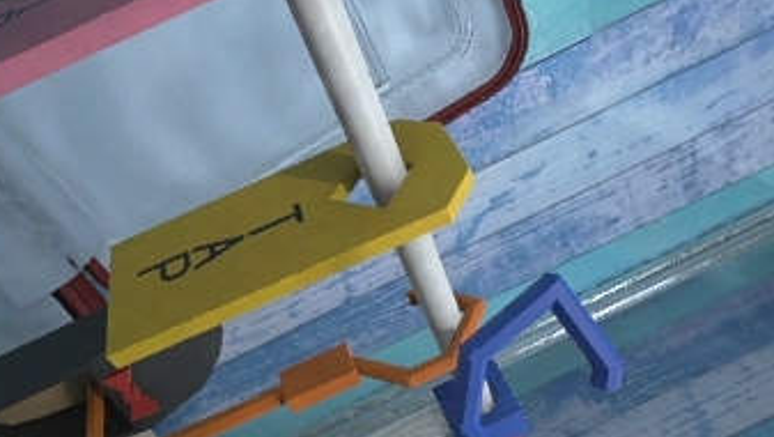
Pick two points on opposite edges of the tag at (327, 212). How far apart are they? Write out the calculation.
Real span ≈ 12.9 cm
Opposite edges: (108, 309), (461, 154)
Apparent span = √((461 - 108)² + (309 - 154)²) = 386 px
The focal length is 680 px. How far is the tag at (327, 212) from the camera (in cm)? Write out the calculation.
Distance from the camera = focal length · real span / apparent span = 680 · 12.9 / 386 = 22.7 cm
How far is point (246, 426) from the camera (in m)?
0.90
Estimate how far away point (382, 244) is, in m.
0.21
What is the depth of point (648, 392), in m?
0.82
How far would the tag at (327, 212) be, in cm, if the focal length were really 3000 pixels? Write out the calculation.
Distance from the camera = focal length · real span / apparent span = 3000 · 12.9 / 386 = 100.3 cm
